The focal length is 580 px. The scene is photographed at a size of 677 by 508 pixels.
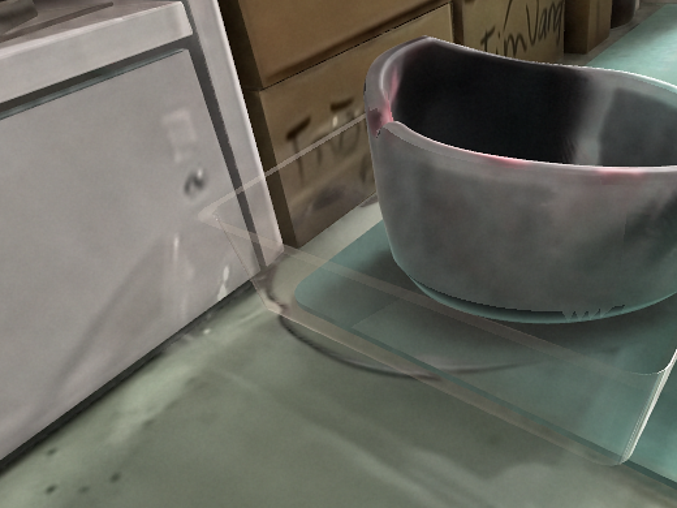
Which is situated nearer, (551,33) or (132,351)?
(132,351)

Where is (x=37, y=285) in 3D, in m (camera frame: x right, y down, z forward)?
(-0.063, 0.007, 0.126)

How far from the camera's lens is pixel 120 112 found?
5.05 inches

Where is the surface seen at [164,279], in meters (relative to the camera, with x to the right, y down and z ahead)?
(-0.043, 0.006, 0.149)

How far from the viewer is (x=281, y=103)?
0.530 ft

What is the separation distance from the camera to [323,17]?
0.162m

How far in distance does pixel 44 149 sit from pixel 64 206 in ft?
0.041

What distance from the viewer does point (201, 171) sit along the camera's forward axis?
0.148m

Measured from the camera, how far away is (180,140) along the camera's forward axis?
141mm

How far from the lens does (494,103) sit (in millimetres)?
169

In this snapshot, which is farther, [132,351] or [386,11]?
[386,11]

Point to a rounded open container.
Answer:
[578, 211]

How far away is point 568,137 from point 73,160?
13.3 centimetres

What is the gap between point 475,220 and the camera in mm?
113

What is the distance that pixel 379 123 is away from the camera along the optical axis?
0.127 meters

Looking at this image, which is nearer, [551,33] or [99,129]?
[99,129]

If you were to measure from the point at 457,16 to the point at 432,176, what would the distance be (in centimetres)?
13.2
